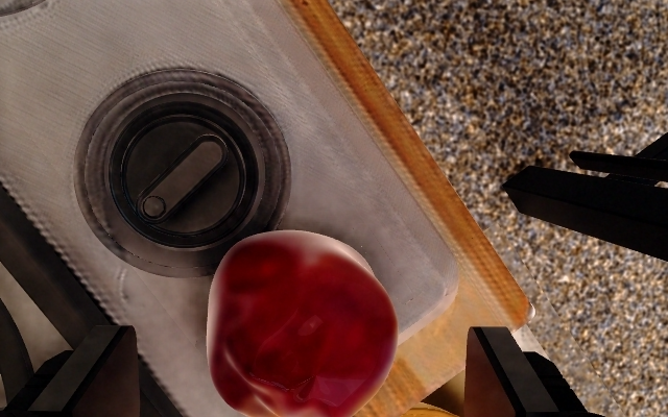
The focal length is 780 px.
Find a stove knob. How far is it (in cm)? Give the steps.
Position in the image: (163, 191)
Opposite edges: (104, 172), (264, 172)
Size in the image = 264 - 104 = 160 px
Actual size ≈ 3.5 cm
Depth = focal length * actual size / size in the image = 780 * 3.5 / 160 = 17.1 cm
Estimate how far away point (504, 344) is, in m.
0.139
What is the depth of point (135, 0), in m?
0.177
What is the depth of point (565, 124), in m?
0.765
